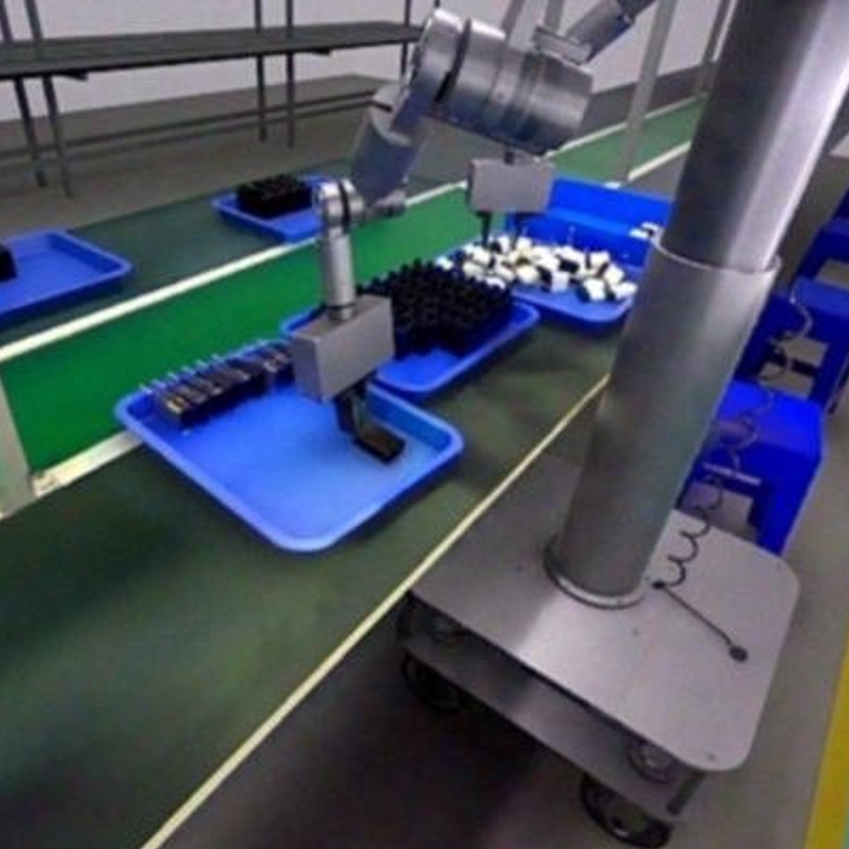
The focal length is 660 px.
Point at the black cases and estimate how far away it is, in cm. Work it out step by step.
Location: (262, 196)
Edge pixels: (238, 205), (312, 188)
Size in pixels = √((312 − 238)² + (205 − 188)²) = 76 px
True size ≈ 19.6 cm
Distance = focal length × true size / size in pixels = 660 × 19.6 / 76 = 170.2 cm
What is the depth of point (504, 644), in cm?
107.0
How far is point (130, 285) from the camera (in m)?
1.28
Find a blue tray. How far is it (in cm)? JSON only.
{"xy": [255, 468], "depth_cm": 84.8}
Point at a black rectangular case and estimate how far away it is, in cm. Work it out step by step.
Location: (372, 434)
Edge pixels: (359, 430), (398, 454)
Size in pixels = √((398 − 359)² + (454 − 430)²) = 46 px
True size ≈ 6.4 cm
Distance = focal length × true size / size in pixels = 660 × 6.4 / 46 = 91.8 cm
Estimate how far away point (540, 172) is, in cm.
120.8
